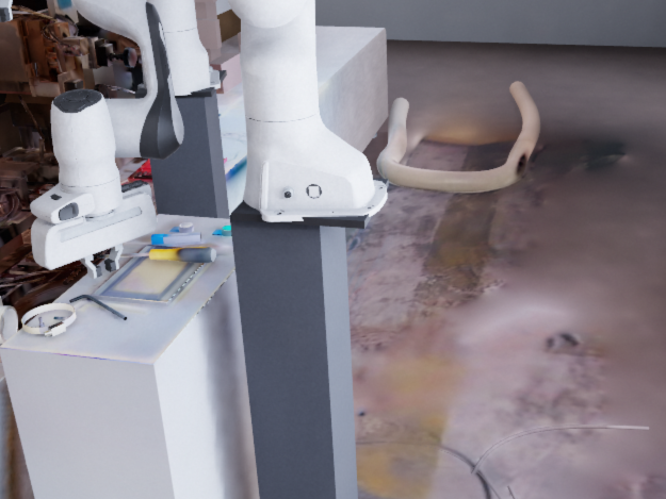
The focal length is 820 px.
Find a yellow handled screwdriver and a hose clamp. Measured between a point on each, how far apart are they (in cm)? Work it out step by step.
Yellow handled screwdriver: pixel (204, 256), depth ≈ 147.9 cm
Hose clamp: pixel (59, 327), depth ≈ 128.5 cm
Gap in the image plane ≈ 20.0 cm
Depth gap = 147.9 − 128.5 = 19.4 cm
Total distance = √(gap in the image plane² + depth gap²) = √(20.0² + 19.4²) = 27.9 cm
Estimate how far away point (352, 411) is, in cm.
150.7
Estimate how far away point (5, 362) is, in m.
1.27
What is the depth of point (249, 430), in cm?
161.5
